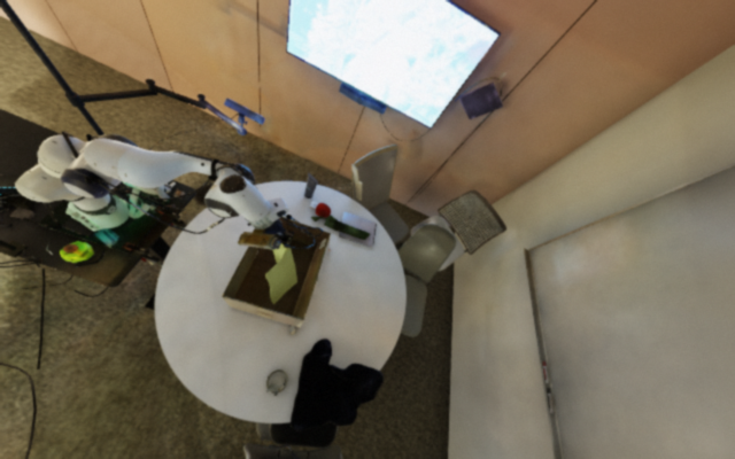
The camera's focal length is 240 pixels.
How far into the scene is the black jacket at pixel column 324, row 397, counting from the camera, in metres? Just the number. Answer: 1.13
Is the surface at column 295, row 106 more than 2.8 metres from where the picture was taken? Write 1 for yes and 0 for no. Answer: 0
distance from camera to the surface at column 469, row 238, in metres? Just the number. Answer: 2.32
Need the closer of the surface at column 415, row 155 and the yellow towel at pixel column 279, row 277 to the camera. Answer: yellow towel at pixel column 279, row 277
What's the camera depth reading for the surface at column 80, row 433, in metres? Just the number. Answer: 1.36
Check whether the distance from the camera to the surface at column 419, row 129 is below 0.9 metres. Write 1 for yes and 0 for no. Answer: 0
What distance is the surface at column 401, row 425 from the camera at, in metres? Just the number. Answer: 1.93
